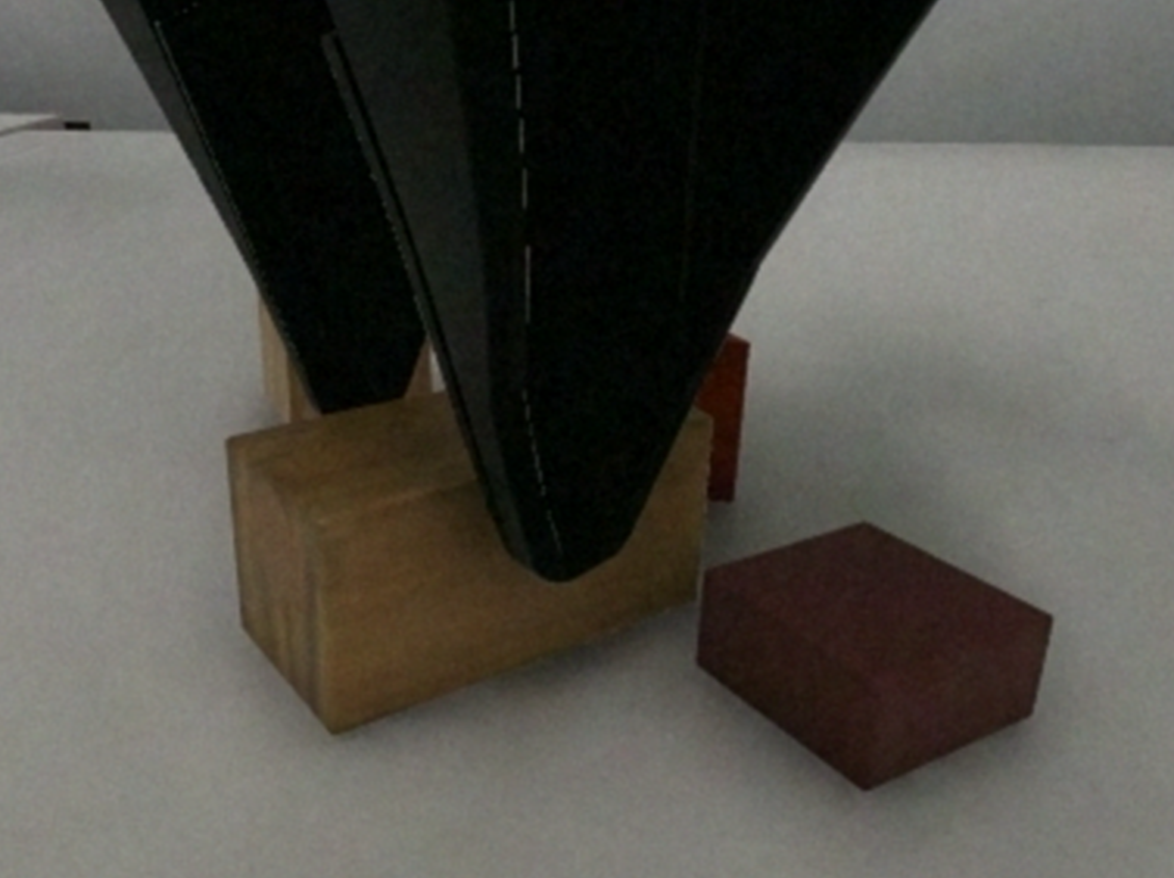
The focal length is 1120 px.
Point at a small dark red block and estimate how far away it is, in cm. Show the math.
Location: (854, 667)
Edges: (703, 576), (1008, 728)
Span in the image = √((1008 - 703)² + (728 - 576)²) = 341 px
Physical span ≈ 3.9 cm
Depth = focal length × physical span / span in the image = 1120 × 3.9 / 341 = 12.8 cm
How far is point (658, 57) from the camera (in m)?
0.096
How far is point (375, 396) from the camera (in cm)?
16.9
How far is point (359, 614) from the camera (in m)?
0.129
